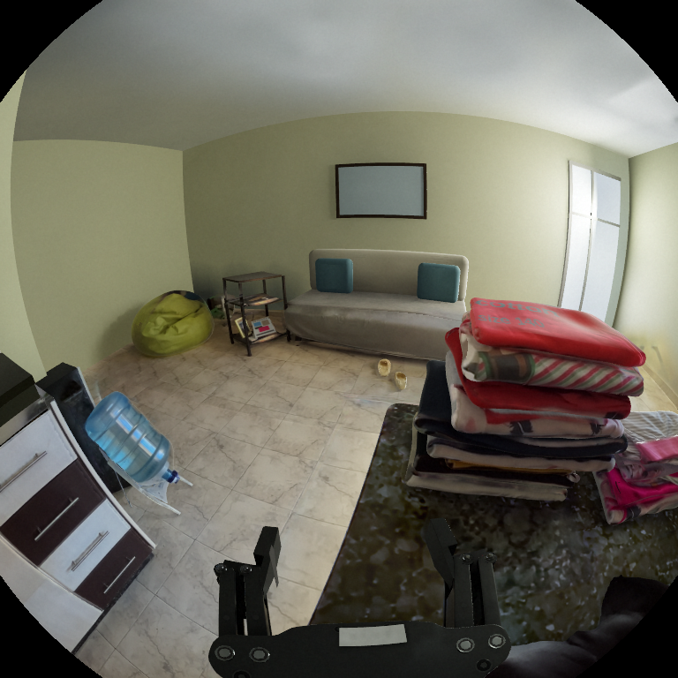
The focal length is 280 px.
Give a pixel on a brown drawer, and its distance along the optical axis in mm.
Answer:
(127, 561), 621 mm

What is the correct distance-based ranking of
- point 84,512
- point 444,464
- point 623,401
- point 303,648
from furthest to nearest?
point 84,512 > point 444,464 > point 623,401 > point 303,648

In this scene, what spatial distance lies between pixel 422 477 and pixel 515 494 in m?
0.13

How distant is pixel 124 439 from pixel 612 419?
141.3 centimetres

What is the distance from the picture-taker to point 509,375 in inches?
8.63

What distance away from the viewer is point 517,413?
238mm

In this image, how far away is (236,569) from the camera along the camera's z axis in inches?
3.34

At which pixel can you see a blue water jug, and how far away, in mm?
[121, 428], 898 mm

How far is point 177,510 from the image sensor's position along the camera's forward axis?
102.7cm

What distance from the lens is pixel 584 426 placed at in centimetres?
20.6

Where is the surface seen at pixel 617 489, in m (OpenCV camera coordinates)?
(0.360, 0.195, 0.202)

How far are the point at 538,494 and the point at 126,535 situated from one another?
122.8 cm

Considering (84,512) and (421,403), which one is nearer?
(421,403)

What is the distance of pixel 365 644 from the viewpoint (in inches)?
1.89

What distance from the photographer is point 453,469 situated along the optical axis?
0.981 ft

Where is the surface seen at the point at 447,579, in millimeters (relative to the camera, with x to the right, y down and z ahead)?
(43, 95, 79)

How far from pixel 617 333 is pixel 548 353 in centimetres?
12.1

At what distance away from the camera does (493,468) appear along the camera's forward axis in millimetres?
281

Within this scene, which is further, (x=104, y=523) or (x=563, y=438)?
(x=104, y=523)
